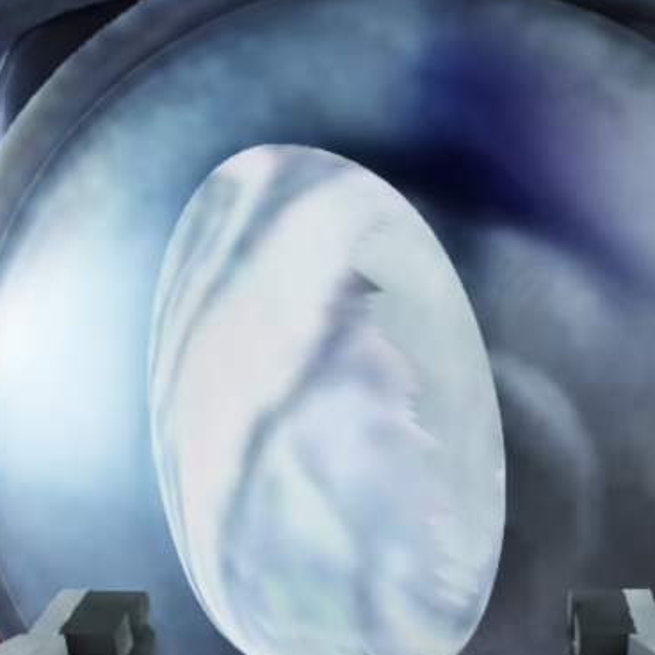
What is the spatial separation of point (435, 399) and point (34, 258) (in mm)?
113

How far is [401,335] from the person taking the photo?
0.592 feet

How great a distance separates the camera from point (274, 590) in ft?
0.61

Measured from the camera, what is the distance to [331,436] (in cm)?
17.8

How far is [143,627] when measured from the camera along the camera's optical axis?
0.17 m

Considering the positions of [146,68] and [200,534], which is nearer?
[200,534]

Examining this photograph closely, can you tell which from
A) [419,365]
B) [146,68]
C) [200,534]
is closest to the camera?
[419,365]

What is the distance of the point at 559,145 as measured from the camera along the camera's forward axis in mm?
214

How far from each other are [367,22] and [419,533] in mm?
119

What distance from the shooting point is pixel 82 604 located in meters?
0.17

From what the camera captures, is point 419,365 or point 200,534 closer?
point 419,365

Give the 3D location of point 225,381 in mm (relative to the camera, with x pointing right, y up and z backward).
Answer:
(-20, -11, -191)

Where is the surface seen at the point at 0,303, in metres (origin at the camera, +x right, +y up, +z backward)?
(-0.079, 0.005, -0.246)

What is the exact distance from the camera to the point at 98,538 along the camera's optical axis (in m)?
0.24

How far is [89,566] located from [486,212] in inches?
5.24

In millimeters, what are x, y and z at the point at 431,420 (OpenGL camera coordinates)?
(20, -18, -176)

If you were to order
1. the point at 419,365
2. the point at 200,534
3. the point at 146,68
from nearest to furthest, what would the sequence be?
the point at 419,365 < the point at 200,534 < the point at 146,68

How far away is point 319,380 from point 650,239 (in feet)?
0.29

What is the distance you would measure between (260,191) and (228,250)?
14mm

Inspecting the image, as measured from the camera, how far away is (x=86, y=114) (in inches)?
9.75

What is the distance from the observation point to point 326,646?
0.607 feet

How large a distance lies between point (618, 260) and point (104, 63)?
13.4cm
